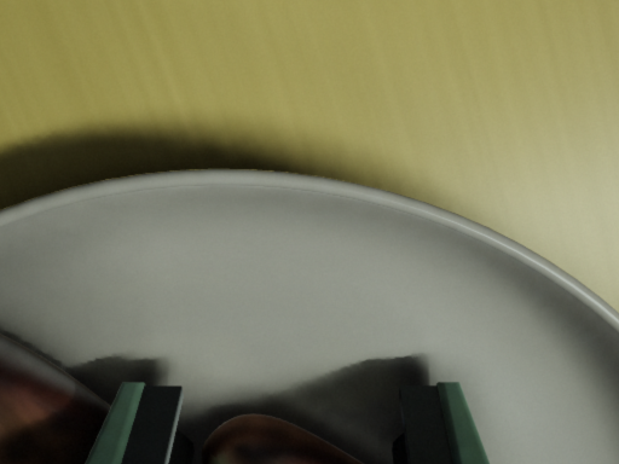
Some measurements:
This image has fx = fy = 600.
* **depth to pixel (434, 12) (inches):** 5.1
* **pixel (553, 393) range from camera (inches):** 5.1
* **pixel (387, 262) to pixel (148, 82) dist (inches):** 2.5
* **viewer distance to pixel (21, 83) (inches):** 5.2
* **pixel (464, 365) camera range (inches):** 5.1
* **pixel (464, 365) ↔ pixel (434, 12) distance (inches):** 3.0
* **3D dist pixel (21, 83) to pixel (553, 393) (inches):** 5.2
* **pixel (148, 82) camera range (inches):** 5.2
